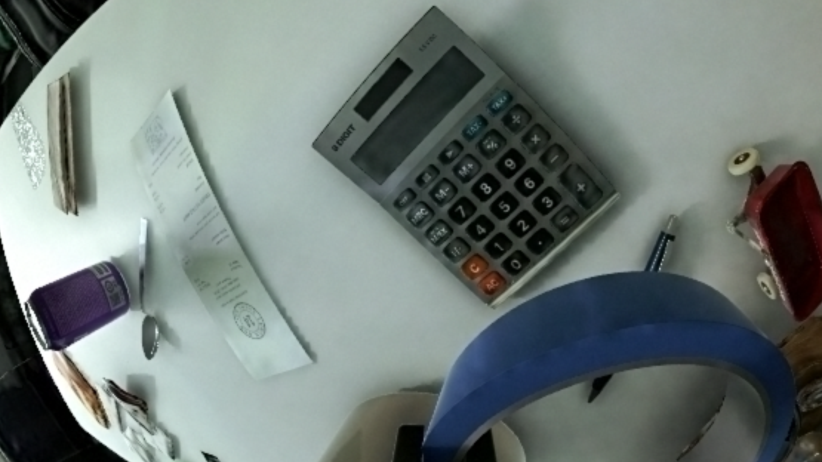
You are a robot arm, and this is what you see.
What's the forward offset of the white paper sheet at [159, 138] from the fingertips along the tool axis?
Approx. 17.2 cm.
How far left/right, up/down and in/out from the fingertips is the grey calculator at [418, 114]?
Move 1.3 cm to the left, 9.8 cm up and 11.4 cm forward.
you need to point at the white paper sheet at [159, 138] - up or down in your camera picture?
Needs to go up.
